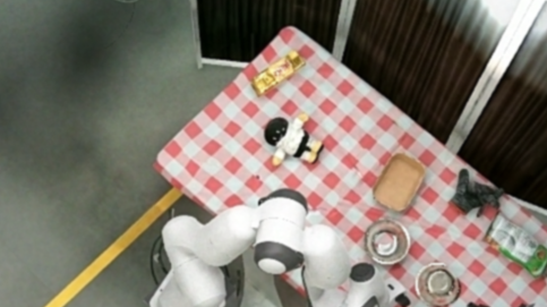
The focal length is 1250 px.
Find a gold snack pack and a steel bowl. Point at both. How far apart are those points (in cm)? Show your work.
Gold snack pack: at (283, 71), depth: about 368.8 cm
Steel bowl: at (394, 252), depth: about 359.3 cm
Gap in the image plane: about 61.5 cm
Depth gap = 368.8 - 359.3 = 9.5 cm
Distance = sqrt(gap in the image plane^2 + depth gap^2) = sqrt(61.5^2 + 9.5^2) = 62.2 cm
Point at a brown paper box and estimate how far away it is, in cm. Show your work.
Pixel: (391, 193)
Opposite edges: (385, 205), (412, 157)
Span in pixels = sqrt((412 - 385)^2 + (205 - 157)^2) = 55 px
Physical span: about 16.3 cm
Depth = focal length * physical span / span in pixels = 1250 * 16.3 / 55 = 370.5 cm
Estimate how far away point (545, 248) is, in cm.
359.8
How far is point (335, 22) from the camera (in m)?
3.930
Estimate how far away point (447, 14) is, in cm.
327.2
